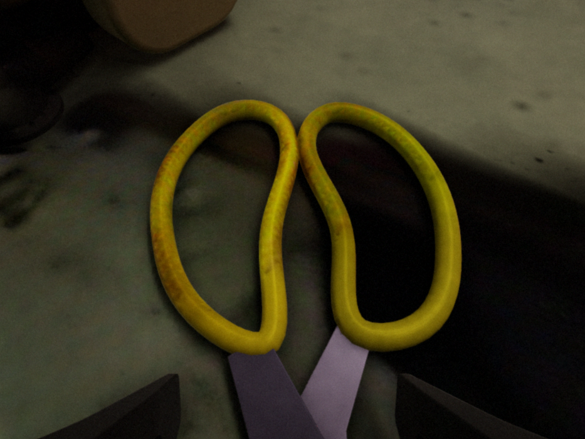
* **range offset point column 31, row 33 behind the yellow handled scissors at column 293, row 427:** 3.3 in
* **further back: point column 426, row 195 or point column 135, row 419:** point column 426, row 195
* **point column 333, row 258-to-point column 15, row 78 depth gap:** 1.4 in
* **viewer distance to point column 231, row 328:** 4.4 in
